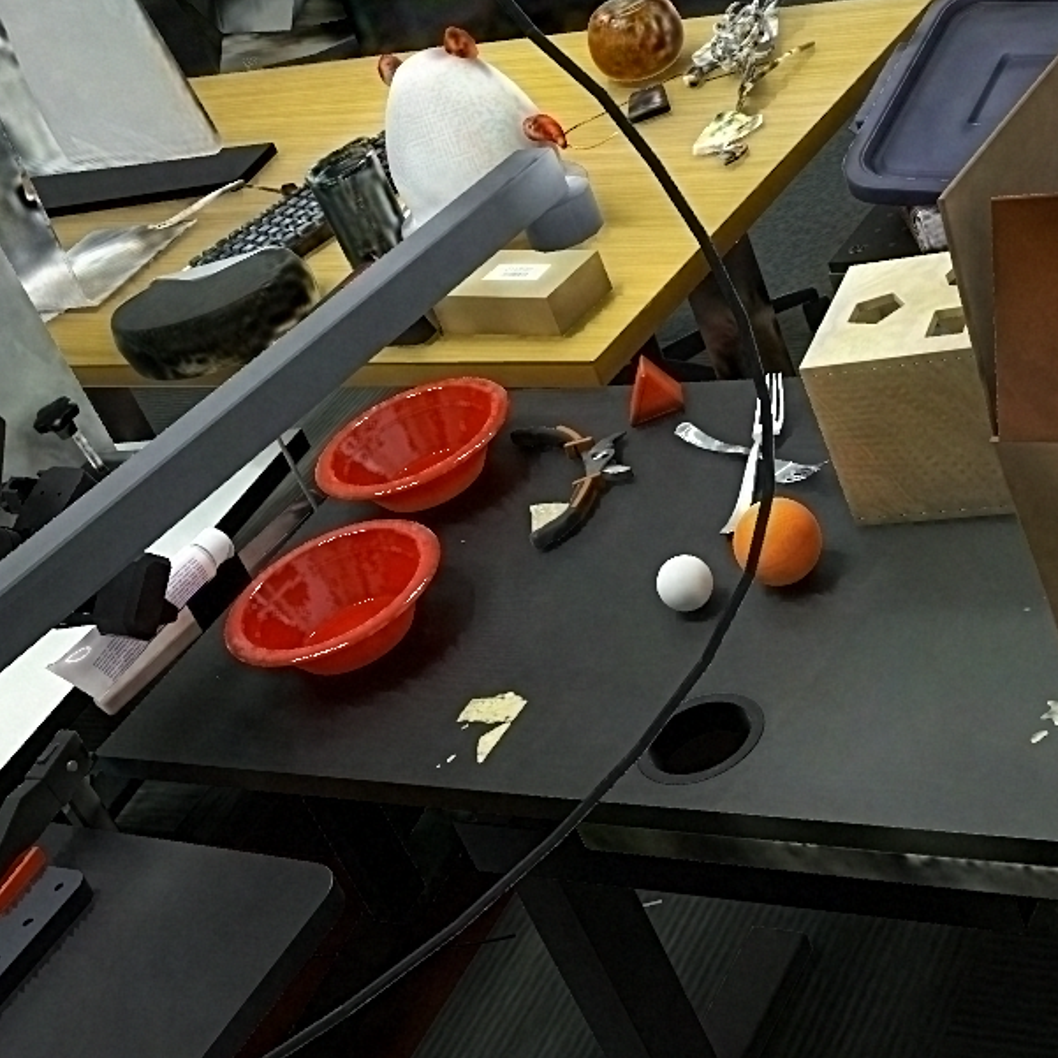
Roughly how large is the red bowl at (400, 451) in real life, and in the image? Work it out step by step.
True span ~ 17.0 cm
Edges: (328, 494), (510, 403)
Apparent span = sqrt((510 - 328)**2 + (494 - 403)**2) = 203 px
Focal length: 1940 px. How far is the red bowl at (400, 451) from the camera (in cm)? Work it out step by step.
Depth = focal length * true span / apparent span = 1940 * 17.0 / 203 = 162.5 cm
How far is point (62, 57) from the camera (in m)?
2.118
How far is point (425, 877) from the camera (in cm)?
237.7
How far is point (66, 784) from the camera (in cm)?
107.2
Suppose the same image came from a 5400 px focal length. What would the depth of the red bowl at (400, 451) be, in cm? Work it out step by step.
Depth = focal length * true span / apparent span = 5400 * 17.0 / 203 = 452.2 cm
